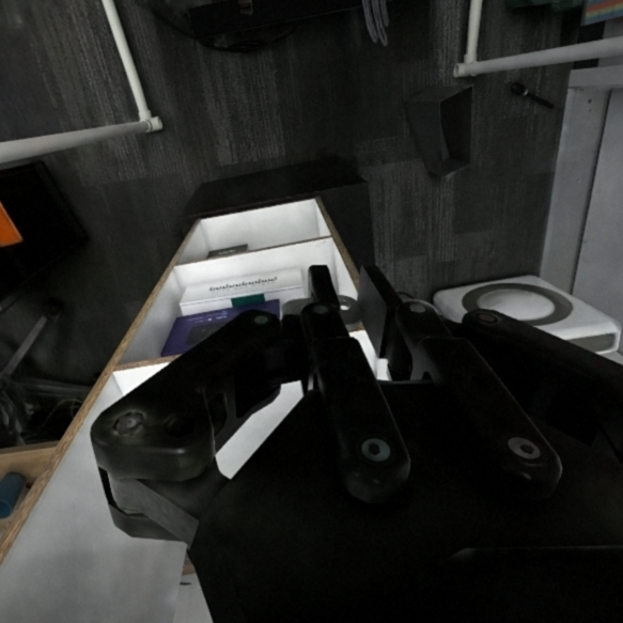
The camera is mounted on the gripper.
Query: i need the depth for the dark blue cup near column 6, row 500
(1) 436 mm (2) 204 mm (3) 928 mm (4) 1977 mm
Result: (3) 928 mm
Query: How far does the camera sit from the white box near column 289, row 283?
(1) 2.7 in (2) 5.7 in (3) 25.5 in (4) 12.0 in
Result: (3) 25.5 in
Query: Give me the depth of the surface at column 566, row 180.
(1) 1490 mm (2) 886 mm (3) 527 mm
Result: (1) 1490 mm
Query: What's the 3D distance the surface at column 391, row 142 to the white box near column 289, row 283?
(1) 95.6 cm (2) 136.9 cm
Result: (1) 95.6 cm
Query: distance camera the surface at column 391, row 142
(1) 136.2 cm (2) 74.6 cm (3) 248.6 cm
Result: (1) 136.2 cm
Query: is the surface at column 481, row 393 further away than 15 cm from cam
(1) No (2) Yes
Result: (1) No
